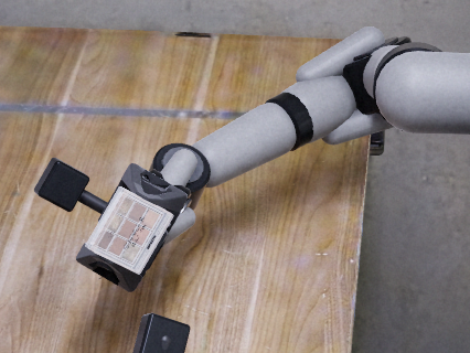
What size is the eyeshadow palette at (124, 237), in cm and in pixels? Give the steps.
Real size ≈ 6.7 cm
Endpoints: (112, 261), (145, 200)
Size in pixels = √((145 - 112)² + (261 - 200)²) = 69 px
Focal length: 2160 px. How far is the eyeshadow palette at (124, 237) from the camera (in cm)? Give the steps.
Distance = focal length · real size / size in pixels = 2160 · 6.7 / 69 = 209.7 cm
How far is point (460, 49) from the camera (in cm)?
289.1
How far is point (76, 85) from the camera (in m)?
2.804
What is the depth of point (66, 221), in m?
2.513
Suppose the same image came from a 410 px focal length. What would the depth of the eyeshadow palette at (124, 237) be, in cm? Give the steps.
Distance = focal length · real size / size in pixels = 410 · 6.7 / 69 = 39.8 cm
